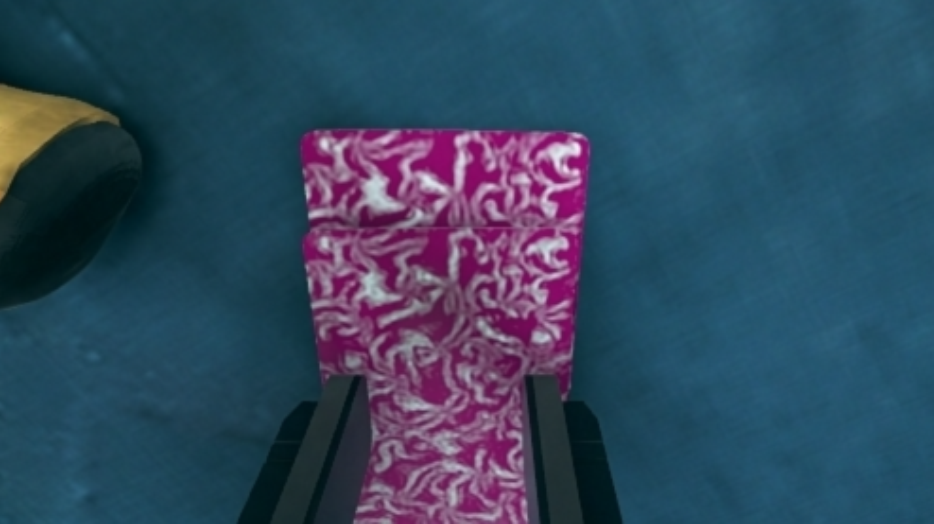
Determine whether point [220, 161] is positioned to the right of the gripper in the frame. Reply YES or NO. NO
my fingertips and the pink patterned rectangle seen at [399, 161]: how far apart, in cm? I'd put it at 5.5 centimetres.
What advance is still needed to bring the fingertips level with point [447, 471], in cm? Looks like 1.9 centimetres.
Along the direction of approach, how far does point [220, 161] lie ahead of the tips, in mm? 20 millimetres in the pointing direction.
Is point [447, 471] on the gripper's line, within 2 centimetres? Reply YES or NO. NO
